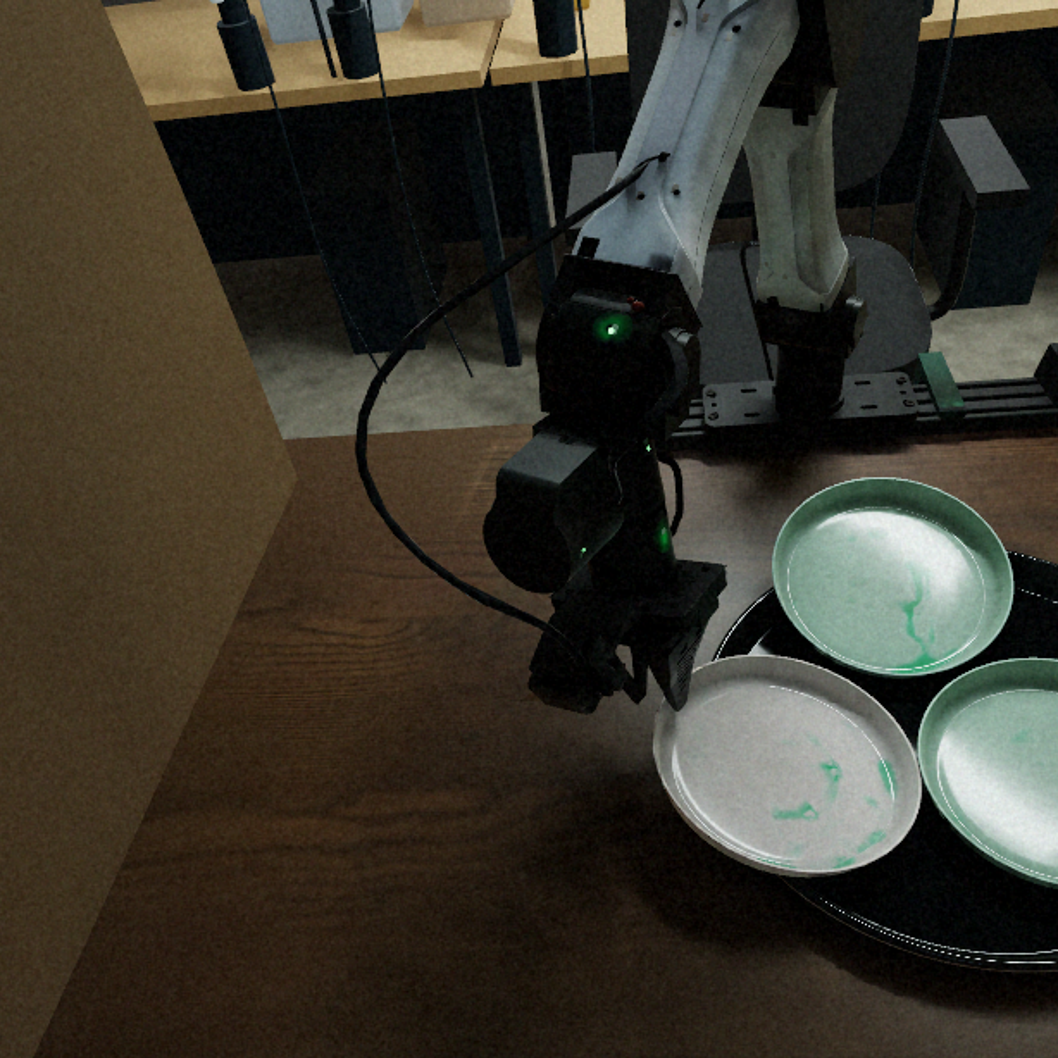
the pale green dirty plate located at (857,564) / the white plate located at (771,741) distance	18.8 cm
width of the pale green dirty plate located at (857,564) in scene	18.5 cm
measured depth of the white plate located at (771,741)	66.4 cm
